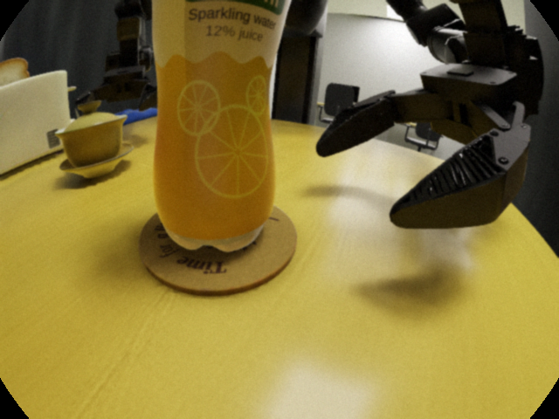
Prompt: Is it the water bottle located at (208, 182) or the saucer located at (67, 167) that's closer to the camera?
Response: the water bottle

Prompt: Is it the spot at pixel (513, 234) or the spot at pixel (490, 280) that's closer to the camera?
Response: the spot at pixel (490, 280)

Prompt: Is it the spot at pixel (149, 208) or the spot at pixel (403, 163) that's closer to the camera?
Response: the spot at pixel (149, 208)

